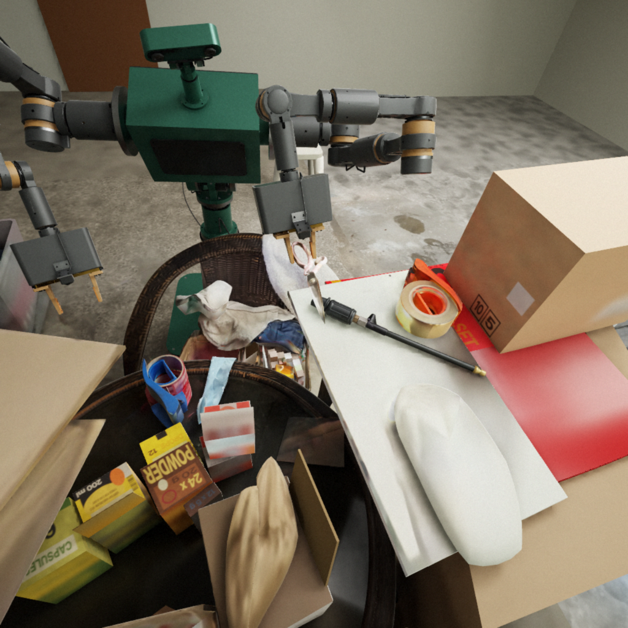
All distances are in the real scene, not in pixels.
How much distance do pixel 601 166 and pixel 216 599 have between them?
1.054m

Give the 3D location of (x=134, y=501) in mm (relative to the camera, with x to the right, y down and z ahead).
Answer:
(-300, 312, 638)

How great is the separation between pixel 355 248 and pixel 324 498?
2109 mm

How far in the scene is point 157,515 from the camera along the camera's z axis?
732 millimetres

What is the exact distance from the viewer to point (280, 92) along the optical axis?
65.6cm

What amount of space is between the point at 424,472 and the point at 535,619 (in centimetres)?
116.7

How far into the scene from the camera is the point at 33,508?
1.711 ft

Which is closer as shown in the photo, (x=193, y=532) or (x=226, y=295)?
(x=193, y=532)

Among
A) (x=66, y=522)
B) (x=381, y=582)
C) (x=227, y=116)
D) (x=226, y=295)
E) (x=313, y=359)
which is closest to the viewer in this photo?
(x=66, y=522)

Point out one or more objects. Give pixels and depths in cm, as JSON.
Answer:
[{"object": "tape roll", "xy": [421, 286], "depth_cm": 84.6}, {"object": "blue tape dispenser", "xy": [172, 402], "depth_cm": 82.0}, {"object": "pink-handled scissors", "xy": [316, 294], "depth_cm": 71.5}, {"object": "white package", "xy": [440, 442], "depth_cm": 62.3}, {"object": "brown packing paper", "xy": [252, 539], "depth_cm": 51.6}, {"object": "yellow box", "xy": [111, 519], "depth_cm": 62.5}]

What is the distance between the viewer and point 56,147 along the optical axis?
39.46 inches

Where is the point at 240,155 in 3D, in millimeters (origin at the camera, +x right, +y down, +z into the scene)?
(-201, -431, 1041)

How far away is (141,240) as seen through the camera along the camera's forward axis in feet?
7.909

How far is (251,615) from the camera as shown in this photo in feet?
1.551

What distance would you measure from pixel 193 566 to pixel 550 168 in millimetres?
1049

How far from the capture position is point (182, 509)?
0.681 meters

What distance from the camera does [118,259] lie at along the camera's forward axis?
2278 mm

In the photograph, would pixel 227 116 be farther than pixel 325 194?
Yes
